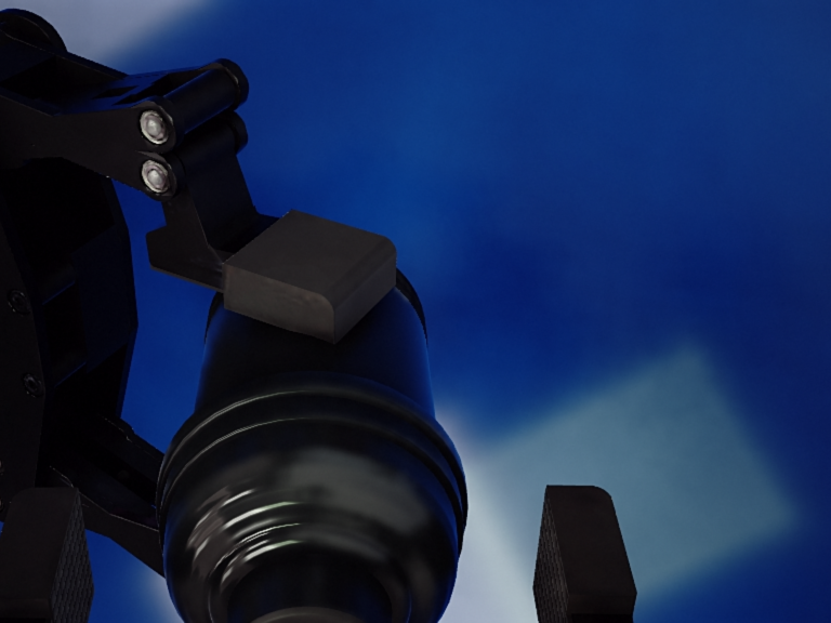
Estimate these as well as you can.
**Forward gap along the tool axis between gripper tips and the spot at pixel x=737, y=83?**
approx. 14.2 cm

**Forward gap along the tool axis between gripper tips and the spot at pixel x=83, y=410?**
approx. 7.1 cm

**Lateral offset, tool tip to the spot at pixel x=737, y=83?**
right by 9.1 cm

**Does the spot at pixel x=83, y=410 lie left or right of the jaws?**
left

